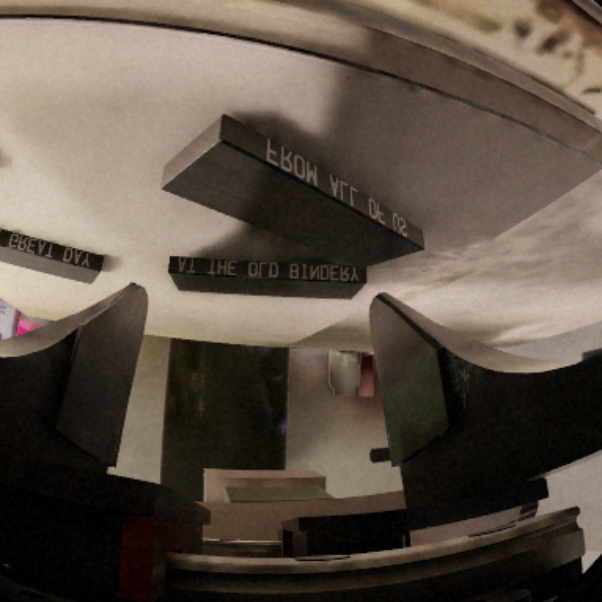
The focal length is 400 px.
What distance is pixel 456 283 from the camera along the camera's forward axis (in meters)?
0.170

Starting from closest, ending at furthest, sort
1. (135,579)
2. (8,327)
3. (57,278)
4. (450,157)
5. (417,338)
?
(135,579), (450,157), (417,338), (57,278), (8,327)

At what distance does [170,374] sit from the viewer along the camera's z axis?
0.451 meters

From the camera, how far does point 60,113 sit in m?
0.061

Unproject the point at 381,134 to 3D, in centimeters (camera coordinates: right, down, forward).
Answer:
(1.6, -3.1, 7.1)

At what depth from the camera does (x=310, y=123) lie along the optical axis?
0.068 meters

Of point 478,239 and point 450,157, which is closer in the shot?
point 450,157

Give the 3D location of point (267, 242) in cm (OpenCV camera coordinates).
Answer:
(-1.0, -1.8, 12.4)

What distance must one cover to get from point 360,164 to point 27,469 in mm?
79

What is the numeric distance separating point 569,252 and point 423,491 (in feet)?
0.342

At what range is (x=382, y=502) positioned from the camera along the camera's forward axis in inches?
7.59

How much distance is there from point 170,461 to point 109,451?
0.349 m

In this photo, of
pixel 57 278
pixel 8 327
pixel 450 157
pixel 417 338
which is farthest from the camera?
pixel 8 327

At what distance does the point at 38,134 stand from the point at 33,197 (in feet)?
0.109

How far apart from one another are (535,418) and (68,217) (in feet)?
0.420

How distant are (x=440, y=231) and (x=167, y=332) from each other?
0.764ft

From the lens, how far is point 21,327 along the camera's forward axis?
22.80 inches

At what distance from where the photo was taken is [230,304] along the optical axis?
0.200 meters

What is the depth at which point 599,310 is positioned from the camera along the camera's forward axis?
0.805 feet

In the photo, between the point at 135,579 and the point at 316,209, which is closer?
the point at 135,579

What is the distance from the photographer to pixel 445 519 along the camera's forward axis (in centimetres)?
7.4

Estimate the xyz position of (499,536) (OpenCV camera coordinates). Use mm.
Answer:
(21, 26, 34)

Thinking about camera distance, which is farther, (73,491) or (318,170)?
(318,170)
